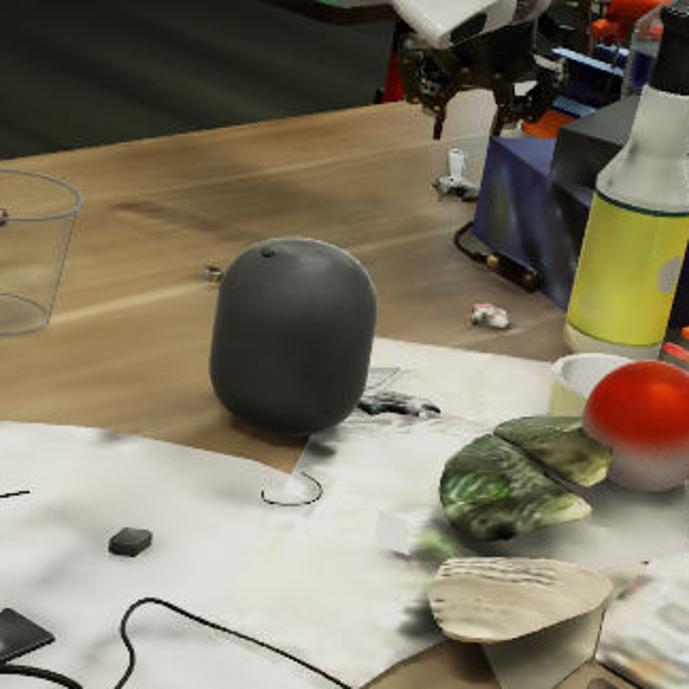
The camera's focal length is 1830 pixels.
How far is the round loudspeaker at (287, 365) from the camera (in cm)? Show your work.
Physical size ≈ 11.6 cm
Edges: (278, 435), (306, 238)
Size in pixels = √((306 − 278)² + (435 − 238)²) = 199 px
Depth = focal length × physical size ÷ size in pixels = 1830 × 11.6 ÷ 199 = 106.7 cm
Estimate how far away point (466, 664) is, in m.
0.867
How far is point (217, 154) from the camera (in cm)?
158.7
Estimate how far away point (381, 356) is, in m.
1.201
